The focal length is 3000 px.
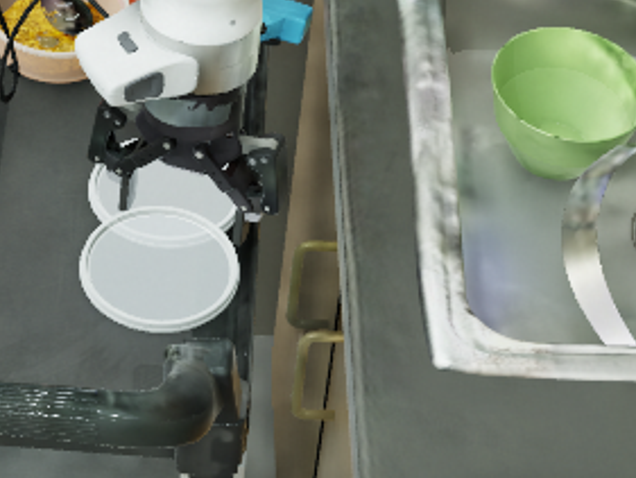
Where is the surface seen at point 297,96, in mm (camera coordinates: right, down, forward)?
(-20, -142, 2992)

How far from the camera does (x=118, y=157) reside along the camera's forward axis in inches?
89.59

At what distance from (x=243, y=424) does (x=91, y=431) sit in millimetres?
162

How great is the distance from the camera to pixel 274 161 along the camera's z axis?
2.218 meters

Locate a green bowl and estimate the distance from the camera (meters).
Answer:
(571, 123), 2.570 meters

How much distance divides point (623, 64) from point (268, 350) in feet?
3.054

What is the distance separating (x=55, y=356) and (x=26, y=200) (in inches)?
6.56

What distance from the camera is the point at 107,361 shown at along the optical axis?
2.210 m

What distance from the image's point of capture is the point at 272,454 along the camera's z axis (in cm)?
325.6

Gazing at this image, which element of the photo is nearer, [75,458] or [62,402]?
[62,402]

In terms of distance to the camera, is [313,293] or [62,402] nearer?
[62,402]

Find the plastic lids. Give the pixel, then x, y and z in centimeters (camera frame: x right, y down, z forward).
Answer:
(143,243), at (-13.3, 0.3, 228.8)

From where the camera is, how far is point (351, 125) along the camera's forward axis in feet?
7.768

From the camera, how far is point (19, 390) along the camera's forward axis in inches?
79.67

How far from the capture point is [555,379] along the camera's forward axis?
2191 millimetres

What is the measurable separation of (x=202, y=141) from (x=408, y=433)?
274 mm

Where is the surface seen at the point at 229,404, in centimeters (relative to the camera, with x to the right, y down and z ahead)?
(-6.3, 11.8, 213.5)

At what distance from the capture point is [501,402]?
2.170 metres
